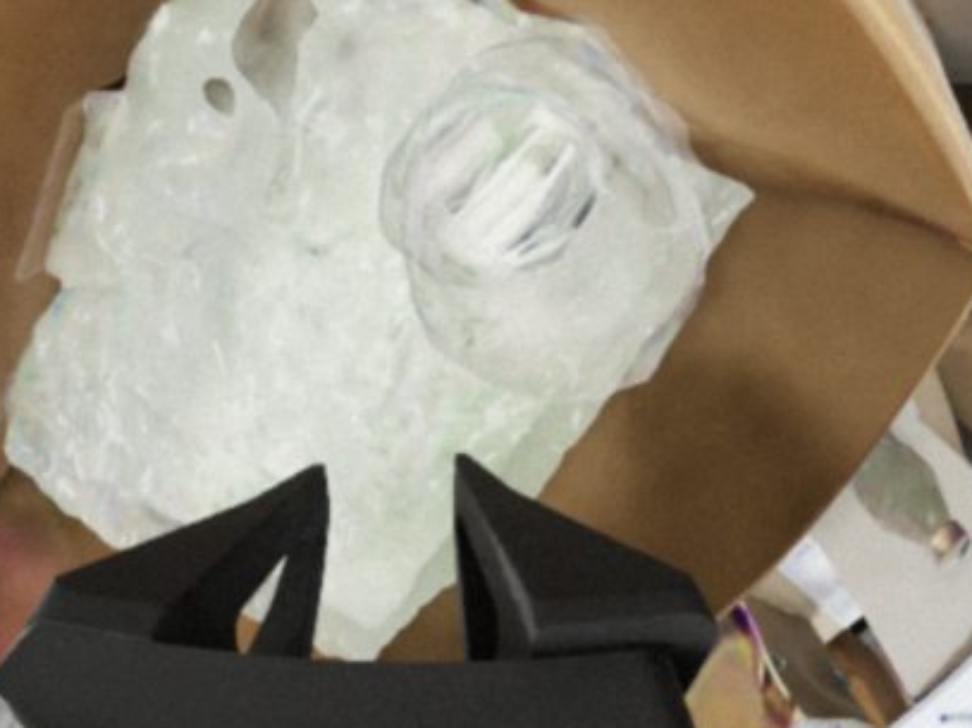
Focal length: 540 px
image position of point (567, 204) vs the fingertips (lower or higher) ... higher
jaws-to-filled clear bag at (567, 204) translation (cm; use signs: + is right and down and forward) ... 8.0, -4.8, 16.9
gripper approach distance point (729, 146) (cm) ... 22.6
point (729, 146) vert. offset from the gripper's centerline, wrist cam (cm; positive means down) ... -9.4
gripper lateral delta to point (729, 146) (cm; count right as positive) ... 20.5
